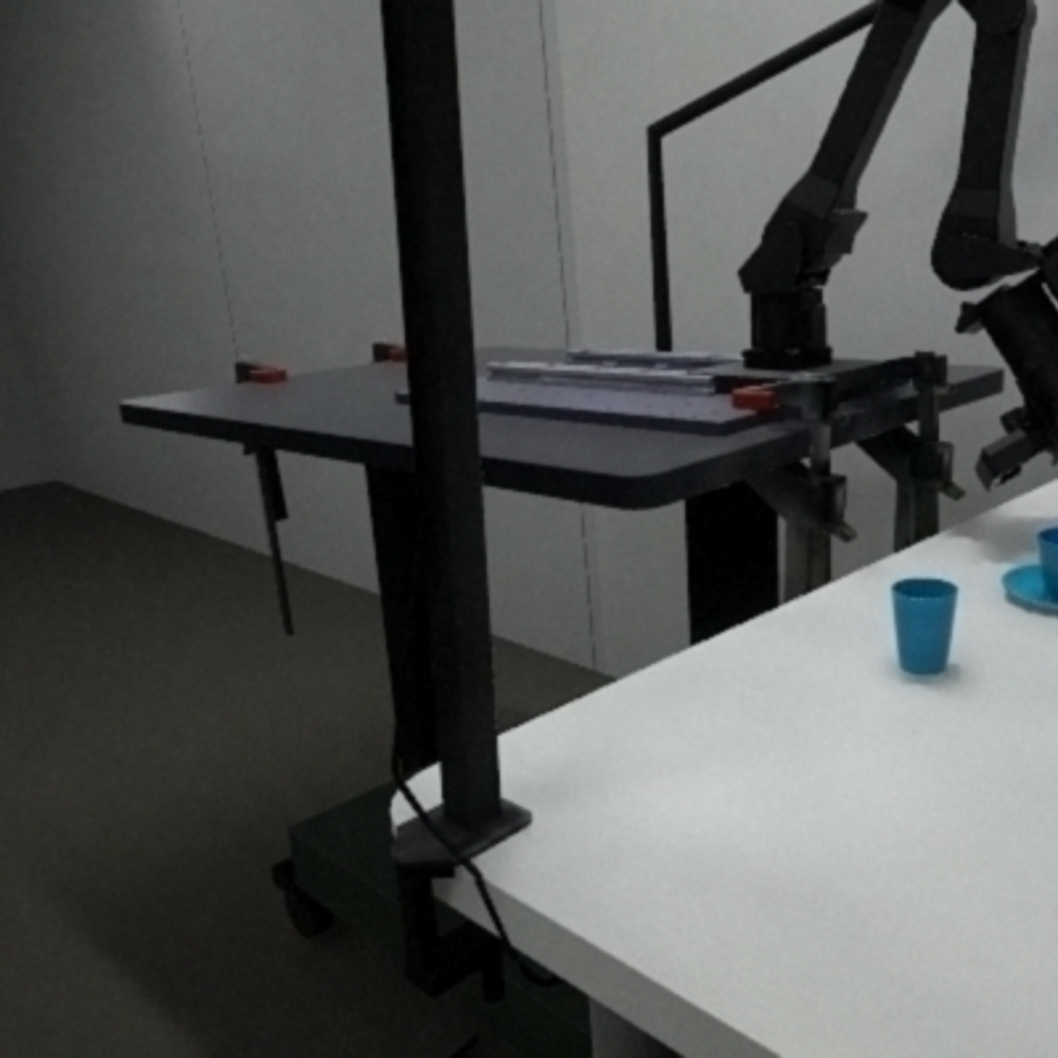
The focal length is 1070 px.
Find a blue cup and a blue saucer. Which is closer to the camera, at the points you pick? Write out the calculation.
Blue cup: at (929, 646), depth ≈ 66.2 cm
Blue saucer: at (1017, 583), depth ≈ 81.5 cm
Compare the depths: 66.2 < 81.5
Answer: blue cup
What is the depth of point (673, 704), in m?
0.65
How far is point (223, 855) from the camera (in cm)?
171.8
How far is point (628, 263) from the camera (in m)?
2.00
